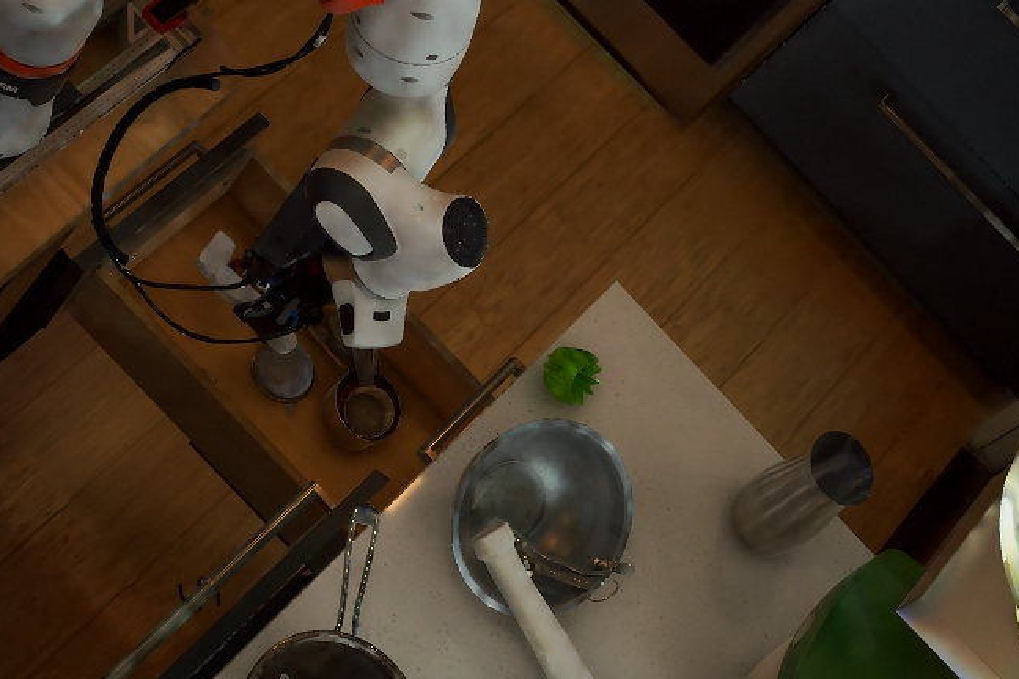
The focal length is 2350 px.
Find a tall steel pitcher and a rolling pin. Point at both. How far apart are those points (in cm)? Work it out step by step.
Tall steel pitcher: at (802, 488), depth ≈ 237.9 cm
Rolling pin: at (540, 624), depth ≈ 225.0 cm
Gap in the image plane ≈ 29.4 cm
Depth gap = 237.9 − 225.0 = 12.9 cm
Straight-line distance = √(gap in the image plane² + depth gap²) = √(29.4² + 12.9²) = 32.1 cm
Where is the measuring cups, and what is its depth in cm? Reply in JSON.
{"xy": [343, 409], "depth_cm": 264.6}
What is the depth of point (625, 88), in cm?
390.3
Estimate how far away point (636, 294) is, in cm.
373.8
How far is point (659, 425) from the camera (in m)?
2.496
